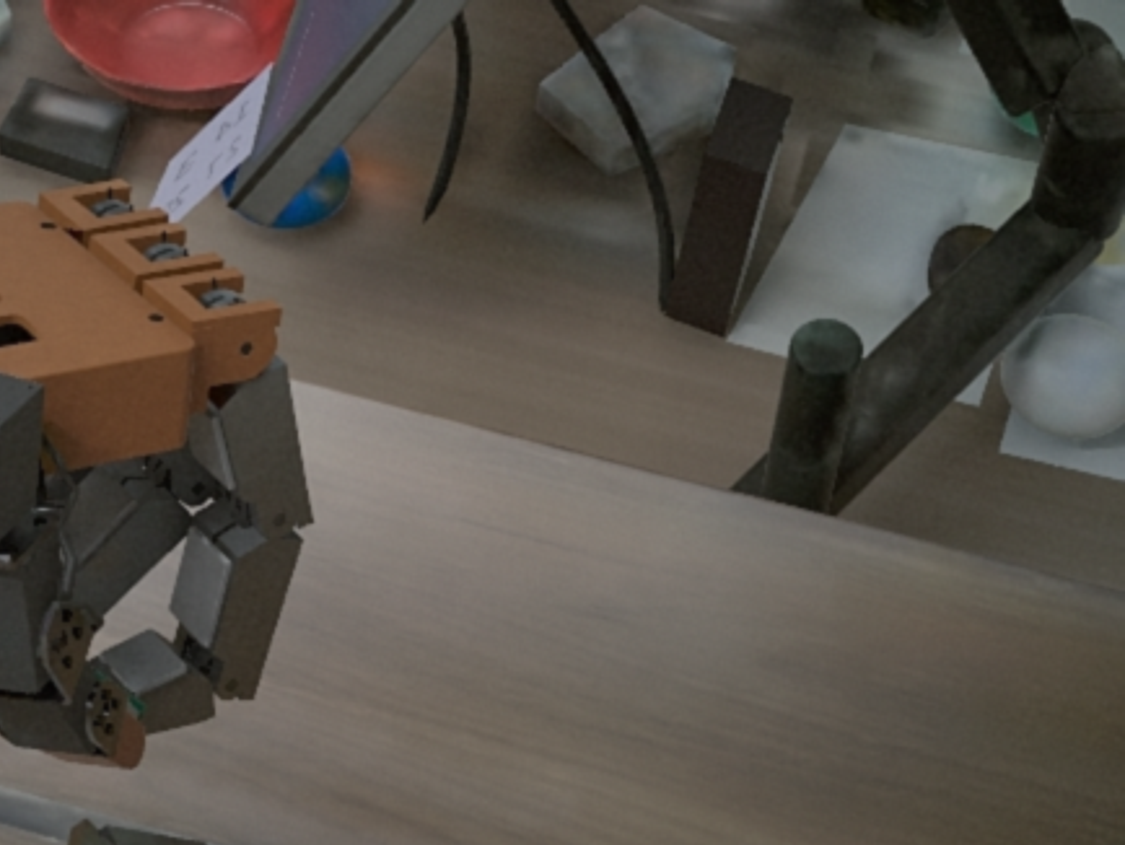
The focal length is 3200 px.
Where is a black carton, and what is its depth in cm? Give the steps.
Location: (716, 208)
Edge pixels: (694, 327), (759, 85)
Span in the image = √((759 − 694)² + (327 − 85)²) = 251 px
Physical span ≈ 14.1 cm
Distance = focal length × physical span ÷ span in the image = 3200 × 14.1 ÷ 251 = 179.8 cm
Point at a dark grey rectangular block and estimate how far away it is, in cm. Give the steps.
Location: (92, 123)
Edge pixels: (8, 112), (123, 151)
Span in the image = √((123 − 8)² + (151 − 112)²) = 121 px
Physical span ≈ 7.1 cm
Distance = focal length × physical span ÷ span in the image = 3200 × 7.1 ÷ 121 = 187.8 cm
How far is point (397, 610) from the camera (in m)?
1.43
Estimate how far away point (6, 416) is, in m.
0.92
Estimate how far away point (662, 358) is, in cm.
175.2
